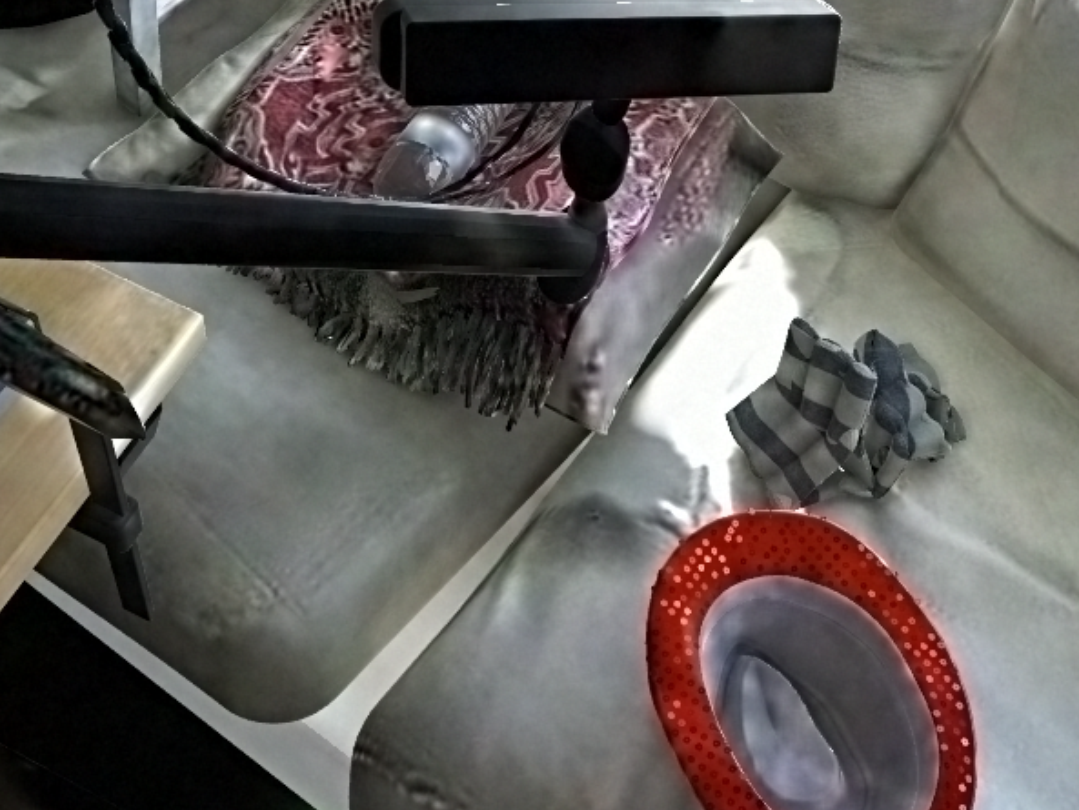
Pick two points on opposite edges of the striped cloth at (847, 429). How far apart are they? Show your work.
Physical span ≈ 14.9 cm
Edge pixels: (787, 328), (886, 493)
Apparent span = √((886 − 787)² + (493 − 328)²) = 192 px
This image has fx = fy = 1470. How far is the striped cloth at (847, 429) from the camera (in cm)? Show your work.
Depth = focal length × physical span / apparent span = 1470 × 14.9 / 192 = 114.1 cm
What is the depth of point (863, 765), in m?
1.019
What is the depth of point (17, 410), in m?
0.749
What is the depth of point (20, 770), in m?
1.309
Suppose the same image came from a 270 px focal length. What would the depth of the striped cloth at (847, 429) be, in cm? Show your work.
Depth = focal length × physical span / apparent span = 270 × 14.9 / 192 = 21.0 cm
